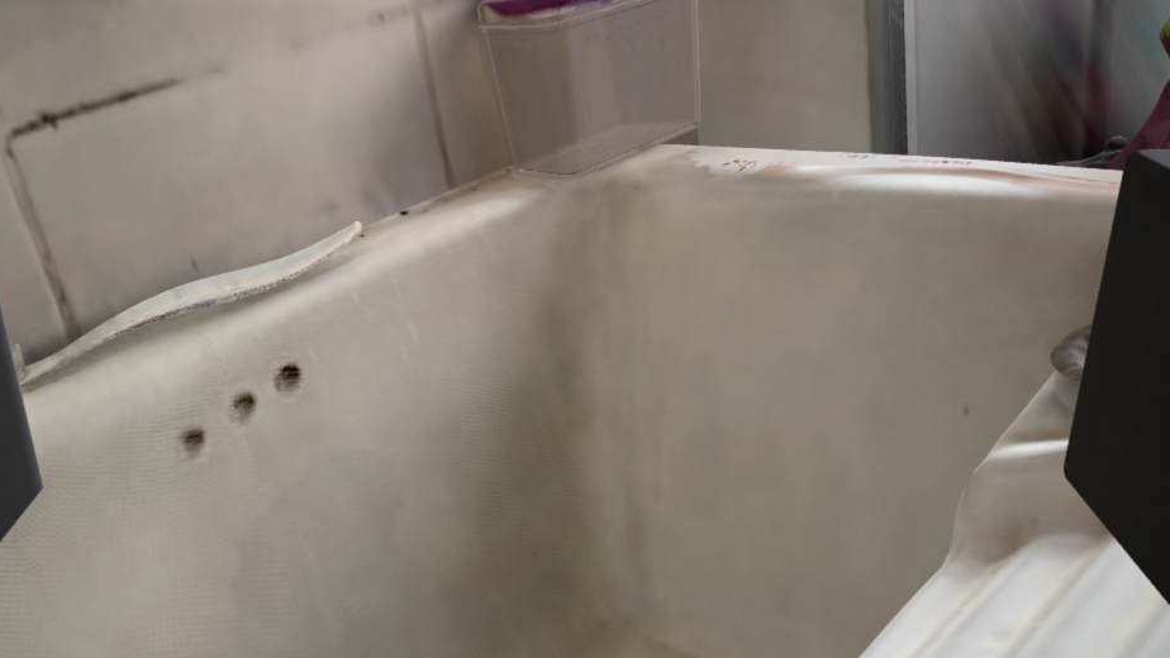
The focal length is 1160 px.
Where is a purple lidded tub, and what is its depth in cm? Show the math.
Location: (642, 62)
Edge pixels: (586, 7), (612, 164)
Apparent size = sqrt((612 - 586)**2 + (164 - 7)**2) = 159 px
Physical size ~ 7.8 cm
Distance from the camera = focal length * physical size / apparent size = 1160 * 7.8 / 159 = 56.9 cm
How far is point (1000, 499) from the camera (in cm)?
38.5
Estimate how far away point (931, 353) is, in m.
0.496
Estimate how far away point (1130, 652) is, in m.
0.283
